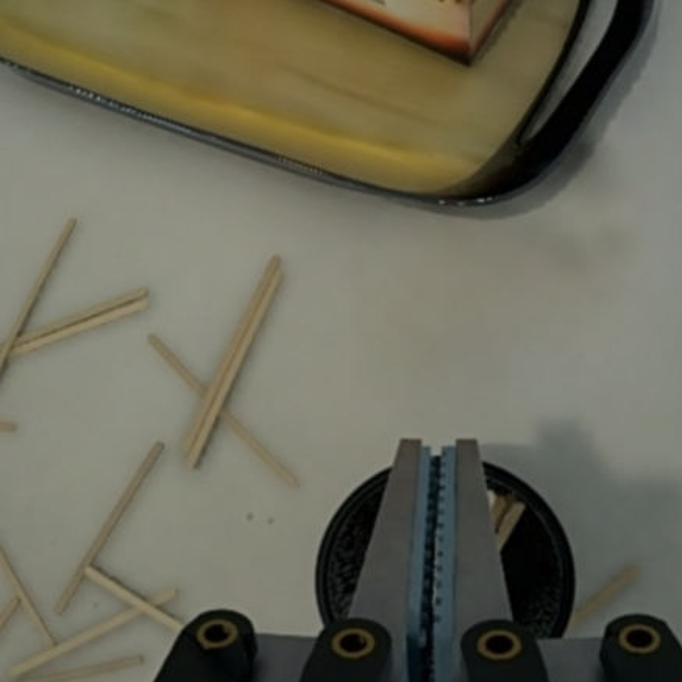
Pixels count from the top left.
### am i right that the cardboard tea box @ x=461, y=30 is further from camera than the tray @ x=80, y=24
no

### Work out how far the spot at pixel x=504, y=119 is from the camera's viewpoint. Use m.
about 0.401 m

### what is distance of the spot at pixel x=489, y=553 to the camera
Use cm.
about 13.5 cm

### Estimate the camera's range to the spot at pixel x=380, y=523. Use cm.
about 14.5 cm

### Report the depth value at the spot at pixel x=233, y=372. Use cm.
about 39.4 cm

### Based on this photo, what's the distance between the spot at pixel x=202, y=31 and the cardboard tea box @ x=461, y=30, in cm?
about 16.1 cm

